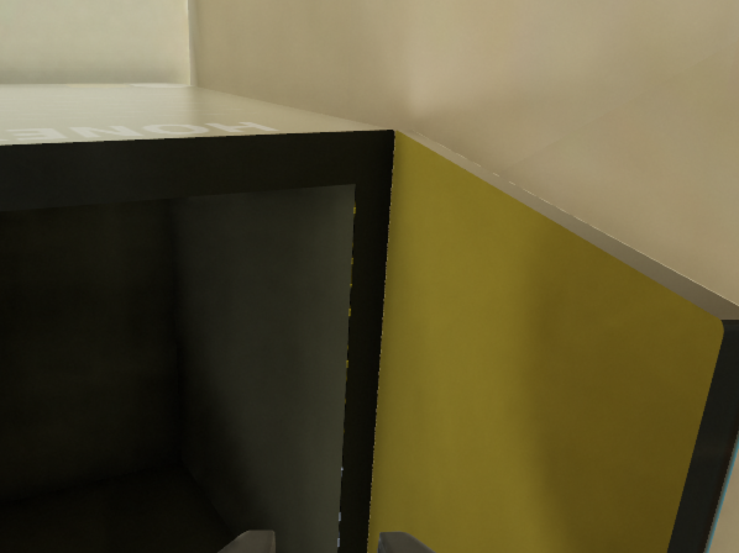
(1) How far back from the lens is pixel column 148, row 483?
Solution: 10.0 inches
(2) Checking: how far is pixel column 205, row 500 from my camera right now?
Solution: 9.7 inches
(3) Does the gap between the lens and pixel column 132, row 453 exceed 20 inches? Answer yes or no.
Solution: no
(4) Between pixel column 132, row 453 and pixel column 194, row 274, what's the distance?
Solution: 3.0 inches
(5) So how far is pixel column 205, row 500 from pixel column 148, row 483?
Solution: 0.9 inches
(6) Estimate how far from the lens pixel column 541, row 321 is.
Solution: 3.1 inches
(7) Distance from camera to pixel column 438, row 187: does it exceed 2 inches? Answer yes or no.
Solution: yes
